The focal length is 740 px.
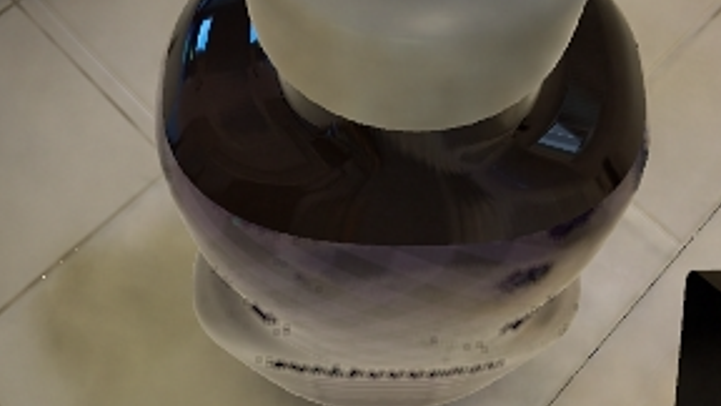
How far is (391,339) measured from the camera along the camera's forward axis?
10.5 cm

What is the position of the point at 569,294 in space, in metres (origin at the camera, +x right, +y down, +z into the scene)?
(0.045, 0.020, 0.160)

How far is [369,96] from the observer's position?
0.057 m

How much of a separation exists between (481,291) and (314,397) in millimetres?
173

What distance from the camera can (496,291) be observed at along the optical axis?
0.087m

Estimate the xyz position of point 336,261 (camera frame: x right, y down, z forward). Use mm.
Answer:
(-2, 6, 80)

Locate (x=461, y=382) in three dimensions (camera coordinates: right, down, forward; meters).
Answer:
(0.031, 0.053, 0.225)

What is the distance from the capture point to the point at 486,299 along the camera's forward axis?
0.089m

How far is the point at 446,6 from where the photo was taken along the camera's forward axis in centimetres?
5.1

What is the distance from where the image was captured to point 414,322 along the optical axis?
95 mm

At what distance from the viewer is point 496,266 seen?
81 millimetres

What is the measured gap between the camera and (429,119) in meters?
0.060

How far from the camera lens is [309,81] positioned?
60 mm

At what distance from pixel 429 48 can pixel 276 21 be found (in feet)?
0.040
